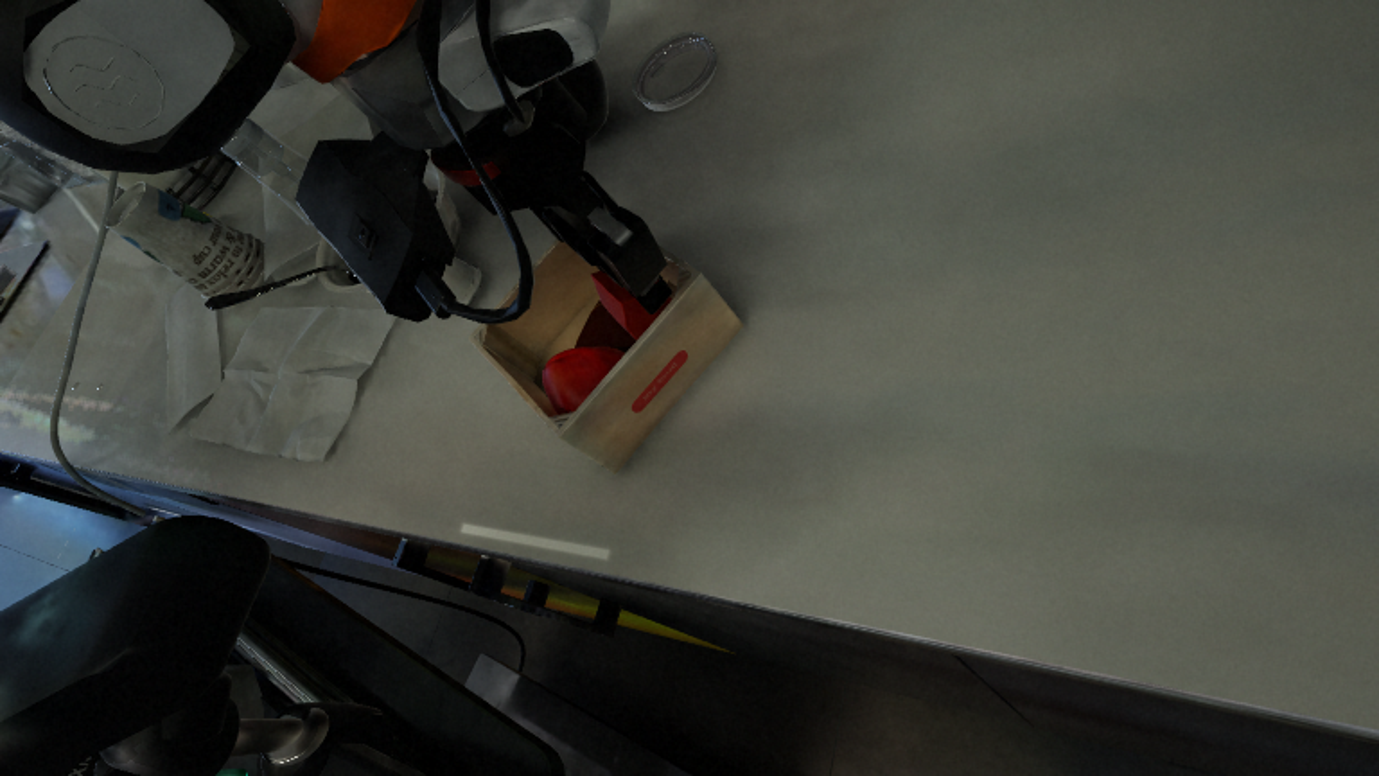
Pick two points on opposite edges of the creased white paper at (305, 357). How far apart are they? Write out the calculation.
True size ≈ 16.1 cm
Edges: (253, 452), (335, 305)
Size in the image = √((335 - 253)² + (452 - 305)²) = 168 px
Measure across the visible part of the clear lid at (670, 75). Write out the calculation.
True size ≈ 8.1 cm
Edges: (643, 103), (709, 37)
Size in the image = √((709 - 643)² + (103 - 37)²) = 93 px
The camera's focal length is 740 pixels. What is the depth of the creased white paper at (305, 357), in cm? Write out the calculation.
Depth = focal length × true size / size in the image = 740 × 16.1 / 168 = 70.9 cm
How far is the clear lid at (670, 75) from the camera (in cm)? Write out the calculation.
Depth = focal length × true size / size in the image = 740 × 8.1 / 93 = 64.5 cm
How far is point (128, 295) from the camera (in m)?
1.01
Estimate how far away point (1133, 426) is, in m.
0.36
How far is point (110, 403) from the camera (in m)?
0.89
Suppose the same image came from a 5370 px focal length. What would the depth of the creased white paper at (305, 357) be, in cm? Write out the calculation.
Depth = focal length × true size / size in the image = 5370 × 16.1 / 168 = 514.6 cm
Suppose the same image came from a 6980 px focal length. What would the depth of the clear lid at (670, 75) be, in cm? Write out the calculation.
Depth = focal length × true size / size in the image = 6980 × 8.1 / 93 = 607.9 cm
